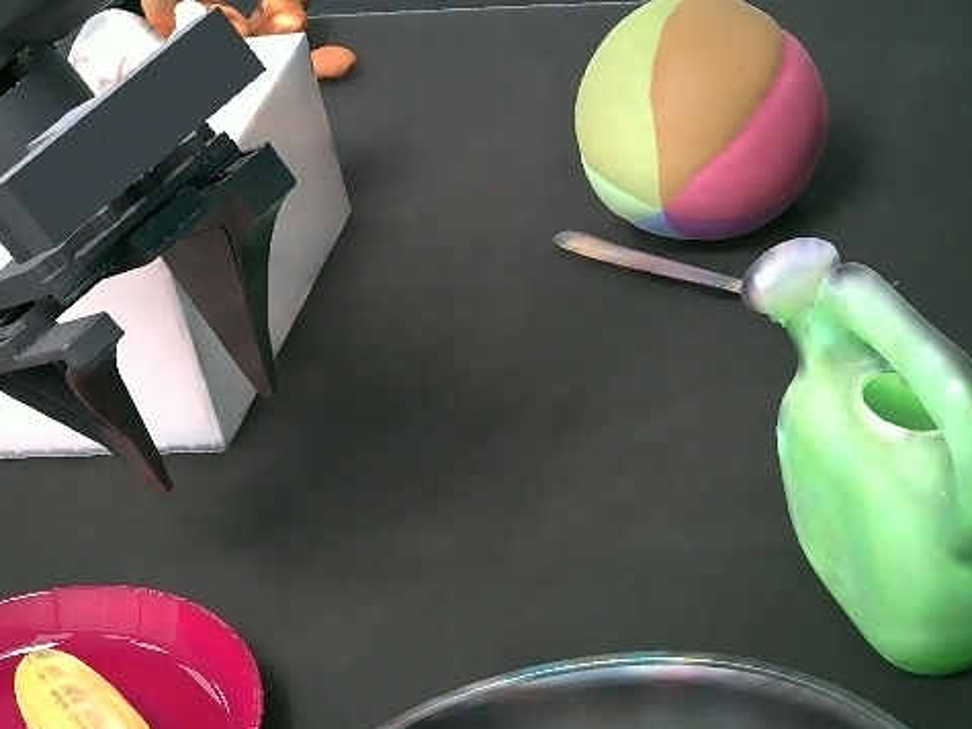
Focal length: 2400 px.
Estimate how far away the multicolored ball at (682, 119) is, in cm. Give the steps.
Physical size ~ 10.9 cm
Edges: (575, 119), (828, 119)
Size in pixels = 828 - 575 = 253 px
Depth = focal length * physical size / size in pixels = 2400 * 10.9 / 253 = 103.4 cm
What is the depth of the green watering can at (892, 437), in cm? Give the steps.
Physical size ~ 13.9 cm
Edges: (854, 262), (945, 673)
Size in pixels = sqrt((945 - 854)**2 + (673 - 262)**2) = 421 px
Depth = focal length * physical size / size in pixels = 2400 * 13.9 / 421 = 79.2 cm
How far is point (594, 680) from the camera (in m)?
0.787
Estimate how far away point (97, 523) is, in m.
1.000
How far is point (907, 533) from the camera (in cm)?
76.9
